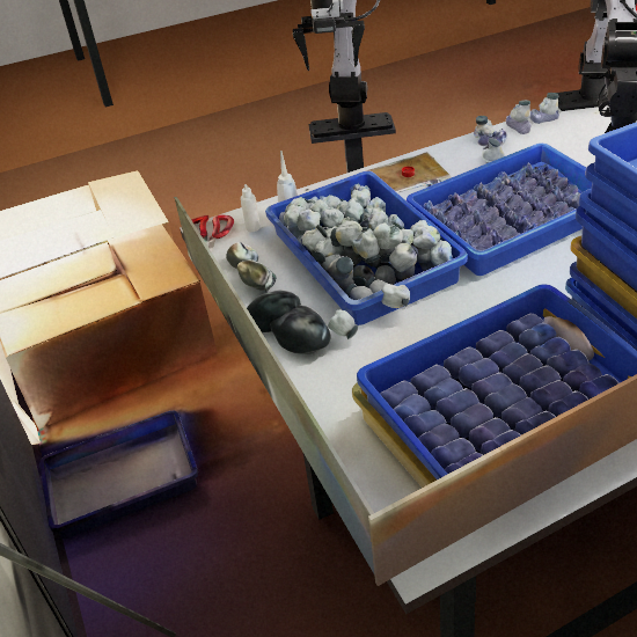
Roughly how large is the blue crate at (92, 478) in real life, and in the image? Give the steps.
Physical size: about 37.5 cm
Endpoints: (45, 500), (190, 448)
Size in the image = sqrt((190 - 45)^2 + (500 - 448)^2) = 154 px
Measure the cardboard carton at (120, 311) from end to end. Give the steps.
Physical size: about 55.0 cm
Endpoints: (6, 360), (199, 278)
Size in the image = sqrt((199 - 6)^2 + (360 - 278)^2) = 210 px
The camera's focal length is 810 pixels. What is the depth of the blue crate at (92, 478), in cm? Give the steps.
Distance from the camera = focal length * physical size / size in the image = 810 * 37.5 / 154 = 197.2 cm
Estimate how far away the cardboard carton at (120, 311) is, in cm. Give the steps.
Distance from the camera = focal length * physical size / size in the image = 810 * 55.0 / 210 = 212.1 cm
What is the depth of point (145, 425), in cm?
222.7
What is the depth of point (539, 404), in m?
1.18
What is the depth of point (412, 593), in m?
1.04
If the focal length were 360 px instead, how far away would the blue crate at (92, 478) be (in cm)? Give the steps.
Distance from the camera = focal length * physical size / size in the image = 360 * 37.5 / 154 = 87.7 cm
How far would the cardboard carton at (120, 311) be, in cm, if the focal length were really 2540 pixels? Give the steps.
Distance from the camera = focal length * physical size / size in the image = 2540 * 55.0 / 210 = 665.2 cm
